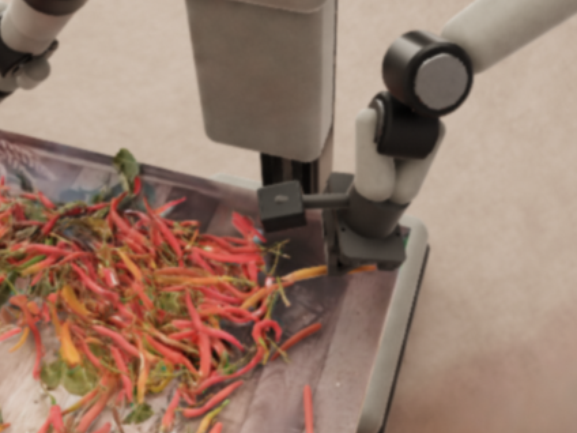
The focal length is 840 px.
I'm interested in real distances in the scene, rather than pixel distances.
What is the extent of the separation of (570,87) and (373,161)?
5.063 feet

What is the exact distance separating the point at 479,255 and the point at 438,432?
1.392 ft

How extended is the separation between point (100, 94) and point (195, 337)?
4.522ft

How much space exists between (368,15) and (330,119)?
1.232 metres

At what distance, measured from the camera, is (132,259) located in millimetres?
942

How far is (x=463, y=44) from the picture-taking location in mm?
690

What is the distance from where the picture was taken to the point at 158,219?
98.8 cm

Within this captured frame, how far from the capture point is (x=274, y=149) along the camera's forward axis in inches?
44.88

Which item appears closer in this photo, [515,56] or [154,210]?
[154,210]

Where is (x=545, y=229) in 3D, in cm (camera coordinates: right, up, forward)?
(57.2, -2.9, 185.7)

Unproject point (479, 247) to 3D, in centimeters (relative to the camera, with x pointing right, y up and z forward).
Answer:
(42.0, -6.7, 183.3)

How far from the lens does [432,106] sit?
0.692 metres

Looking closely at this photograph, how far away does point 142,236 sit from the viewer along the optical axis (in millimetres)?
957

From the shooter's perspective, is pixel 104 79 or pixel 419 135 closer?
pixel 419 135

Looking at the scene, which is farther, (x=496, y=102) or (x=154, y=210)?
(x=496, y=102)

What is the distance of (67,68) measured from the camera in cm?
220.0

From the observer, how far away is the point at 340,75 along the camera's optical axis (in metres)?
2.163
